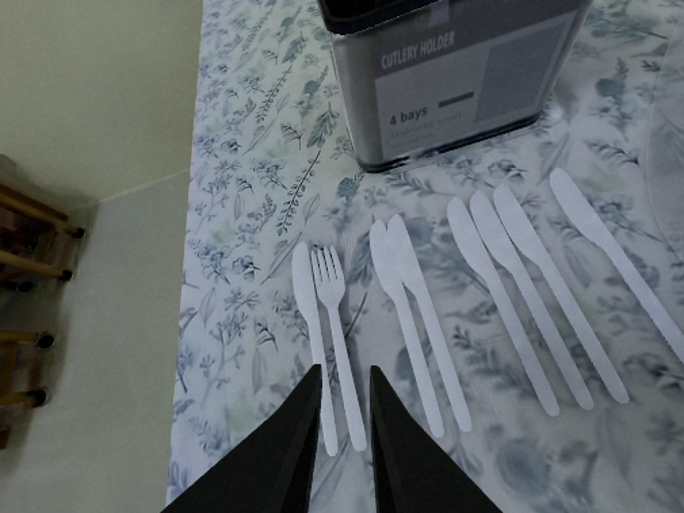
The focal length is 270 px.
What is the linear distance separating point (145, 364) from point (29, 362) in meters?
0.655

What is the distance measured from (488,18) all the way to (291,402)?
0.235 metres

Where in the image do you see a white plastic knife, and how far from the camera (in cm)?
(485, 213), 22.9 cm

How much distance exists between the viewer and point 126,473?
960 mm

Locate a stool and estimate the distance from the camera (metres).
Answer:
[8,344], 1.125 metres

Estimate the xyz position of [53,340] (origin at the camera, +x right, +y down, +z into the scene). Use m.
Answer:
(-1.318, 0.386, 1.241)

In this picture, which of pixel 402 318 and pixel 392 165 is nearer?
pixel 402 318

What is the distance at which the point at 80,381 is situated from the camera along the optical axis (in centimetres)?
114.8

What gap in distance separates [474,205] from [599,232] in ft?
0.291

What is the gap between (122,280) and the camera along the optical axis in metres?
1.310

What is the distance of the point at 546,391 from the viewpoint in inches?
6.84

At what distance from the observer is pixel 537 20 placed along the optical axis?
17.5 centimetres

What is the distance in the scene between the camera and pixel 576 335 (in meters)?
0.183

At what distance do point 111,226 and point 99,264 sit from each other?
22.3 centimetres

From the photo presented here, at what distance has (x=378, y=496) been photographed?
7.8 cm

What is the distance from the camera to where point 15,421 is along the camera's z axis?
1.145 m

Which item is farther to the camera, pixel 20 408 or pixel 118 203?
pixel 118 203

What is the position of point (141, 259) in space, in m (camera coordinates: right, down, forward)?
(-0.987, 0.015, 1.337)
